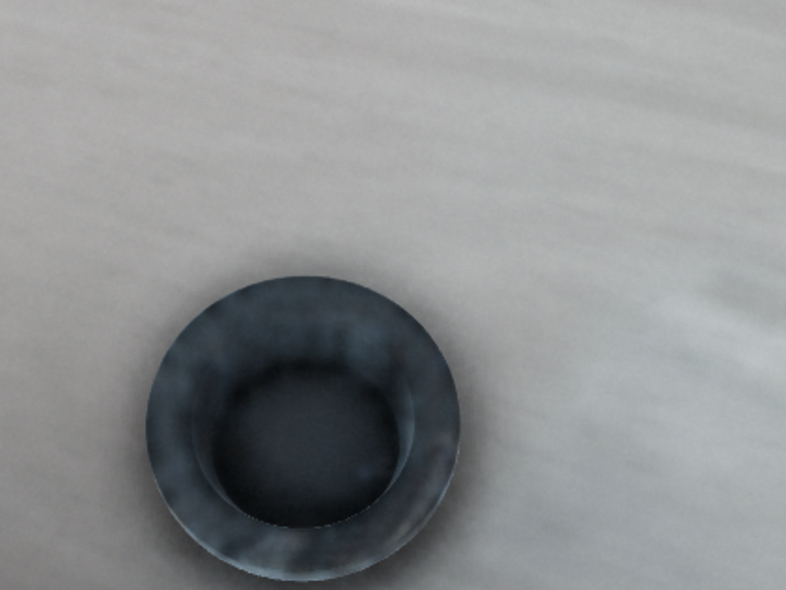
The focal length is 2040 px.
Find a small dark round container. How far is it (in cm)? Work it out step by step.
Location: (288, 387)
Edge pixels: (145, 428), (461, 428)
Apparent span = 461 − 145 = 316 px
True span ≈ 4.0 cm
Depth = focal length × true span ÷ apparent span = 2040 × 4.0 ÷ 316 = 25.8 cm
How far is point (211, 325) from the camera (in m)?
0.263
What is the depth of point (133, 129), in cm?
29.1
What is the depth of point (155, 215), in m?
0.286
